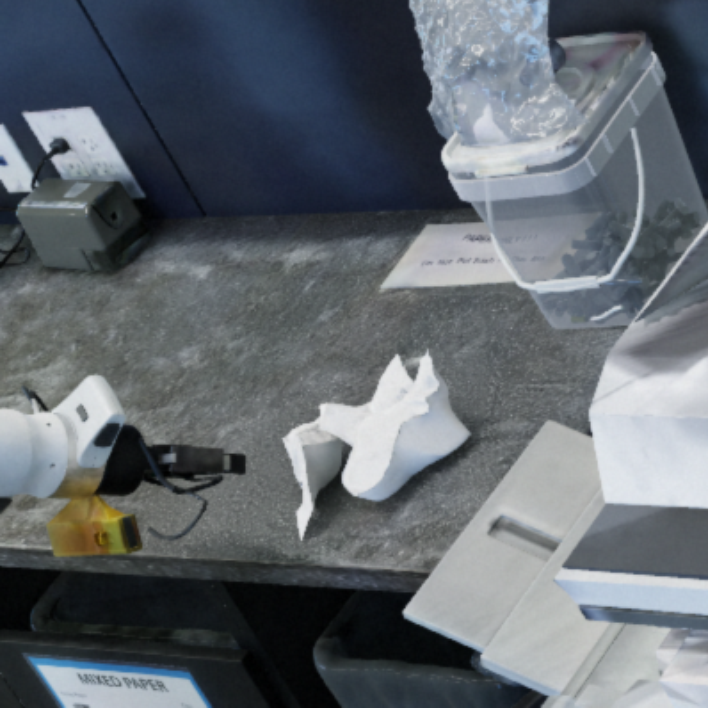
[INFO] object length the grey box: 0.6 feet
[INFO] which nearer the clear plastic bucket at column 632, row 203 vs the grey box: the clear plastic bucket
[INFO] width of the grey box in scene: 0.4 feet
